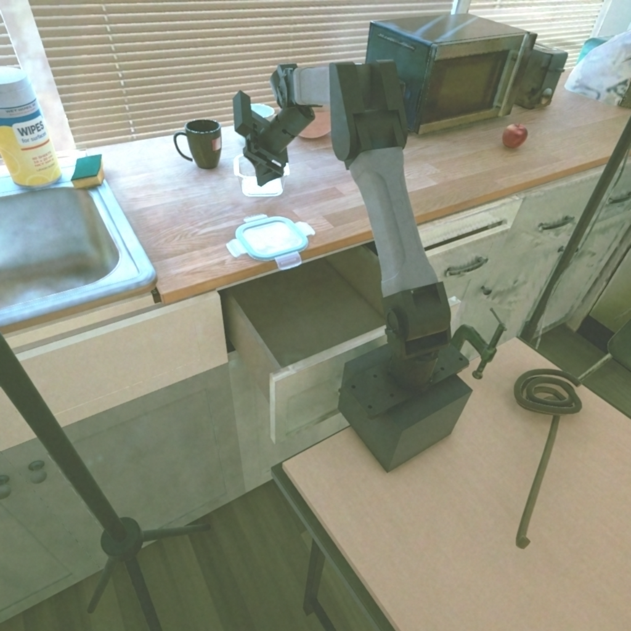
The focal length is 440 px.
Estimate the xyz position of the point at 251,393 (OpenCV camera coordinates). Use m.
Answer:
(-0.156, 0.190, 1.080)

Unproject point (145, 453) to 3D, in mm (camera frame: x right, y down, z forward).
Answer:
(-390, 315, 1012)

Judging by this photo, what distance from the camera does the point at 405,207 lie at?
1.956ft

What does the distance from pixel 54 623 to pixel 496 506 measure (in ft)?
3.988

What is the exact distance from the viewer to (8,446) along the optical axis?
0.788m

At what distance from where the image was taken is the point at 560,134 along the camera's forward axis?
142.0 centimetres

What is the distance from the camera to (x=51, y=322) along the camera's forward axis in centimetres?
72.1

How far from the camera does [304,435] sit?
1.367m

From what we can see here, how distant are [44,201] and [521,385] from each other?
1079 mm

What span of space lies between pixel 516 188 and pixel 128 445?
1139 millimetres

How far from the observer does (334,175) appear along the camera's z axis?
1.135 meters

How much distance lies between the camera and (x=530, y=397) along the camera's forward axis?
785mm

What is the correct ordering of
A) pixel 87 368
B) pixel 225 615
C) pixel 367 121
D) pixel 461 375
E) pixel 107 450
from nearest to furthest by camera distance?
1. pixel 367 121
2. pixel 87 368
3. pixel 461 375
4. pixel 107 450
5. pixel 225 615

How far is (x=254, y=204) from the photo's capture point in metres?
1.012

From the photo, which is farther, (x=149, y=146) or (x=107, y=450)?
(x=149, y=146)

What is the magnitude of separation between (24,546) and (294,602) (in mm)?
705

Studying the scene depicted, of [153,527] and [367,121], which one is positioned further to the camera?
[153,527]
